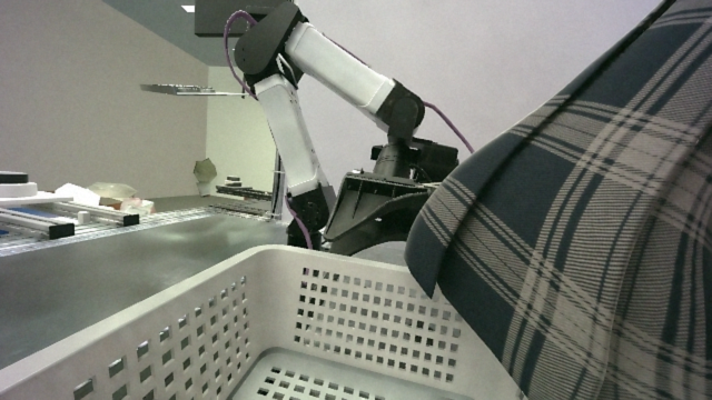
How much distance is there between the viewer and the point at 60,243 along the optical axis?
0.381 m

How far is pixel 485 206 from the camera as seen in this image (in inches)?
5.05

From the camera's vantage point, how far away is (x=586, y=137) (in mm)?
108

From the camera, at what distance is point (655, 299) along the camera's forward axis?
8.9 cm

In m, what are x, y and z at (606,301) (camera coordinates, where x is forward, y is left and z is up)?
(0.084, -0.101, -0.041)

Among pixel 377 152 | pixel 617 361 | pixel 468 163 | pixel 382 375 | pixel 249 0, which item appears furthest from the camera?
pixel 249 0

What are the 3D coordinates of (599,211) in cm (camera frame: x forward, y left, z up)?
(9.2, -10.7, -0.5)

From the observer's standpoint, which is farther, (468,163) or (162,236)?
(162,236)

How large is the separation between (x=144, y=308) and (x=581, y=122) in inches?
10.10

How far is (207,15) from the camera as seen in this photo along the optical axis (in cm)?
76.0

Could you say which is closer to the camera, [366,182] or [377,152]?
[366,182]

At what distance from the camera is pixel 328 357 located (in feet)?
0.675

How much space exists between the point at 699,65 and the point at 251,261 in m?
0.290

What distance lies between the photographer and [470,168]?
0.471 feet

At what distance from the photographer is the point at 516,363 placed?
0.351 feet

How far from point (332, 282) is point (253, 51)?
1.173 ft

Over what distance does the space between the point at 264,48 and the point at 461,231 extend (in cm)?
37.4
